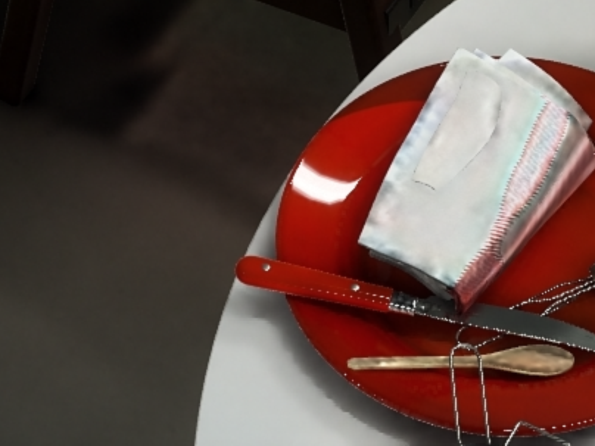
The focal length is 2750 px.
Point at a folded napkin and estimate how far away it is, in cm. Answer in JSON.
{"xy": [519, 119], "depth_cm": 156.3}
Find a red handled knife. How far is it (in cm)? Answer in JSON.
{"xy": [402, 303], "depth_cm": 150.0}
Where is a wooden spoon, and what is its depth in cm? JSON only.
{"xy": [554, 365], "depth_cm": 149.3}
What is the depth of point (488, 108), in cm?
156.2
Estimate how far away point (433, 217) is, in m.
1.515
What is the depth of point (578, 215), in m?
1.563
